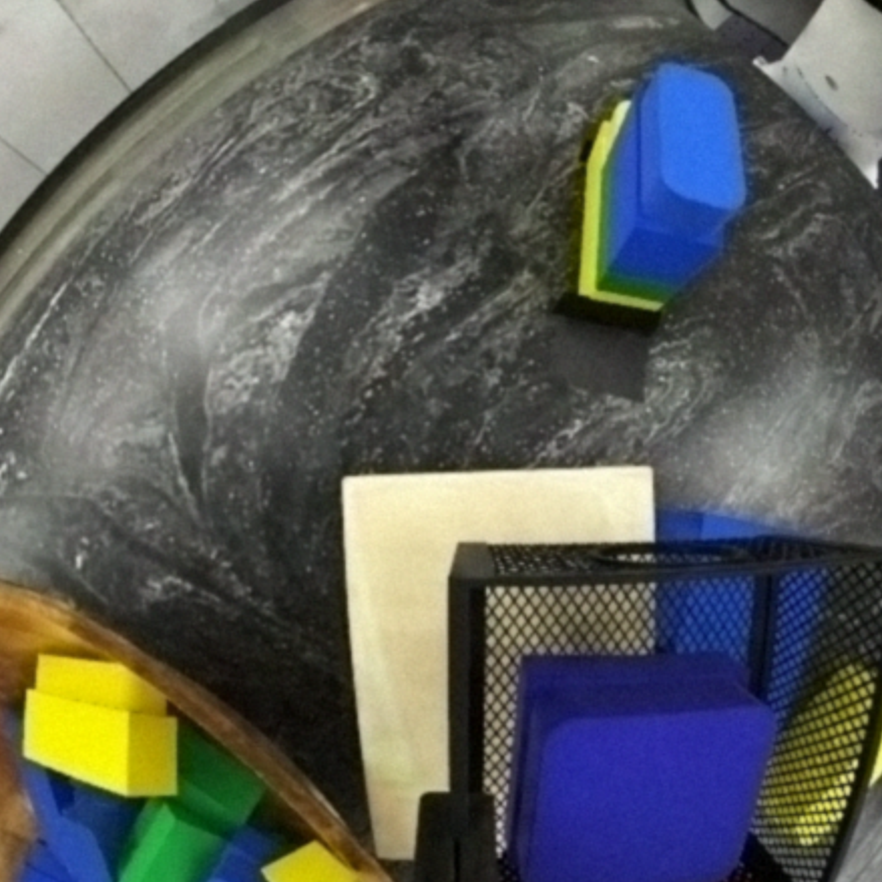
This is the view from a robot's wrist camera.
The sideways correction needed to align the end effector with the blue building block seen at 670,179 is 6 centimeters right.
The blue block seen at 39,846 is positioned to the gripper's left.
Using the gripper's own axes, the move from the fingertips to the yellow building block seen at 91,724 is 17 centimeters left, 5 centimeters down and 6 centimeters forward.
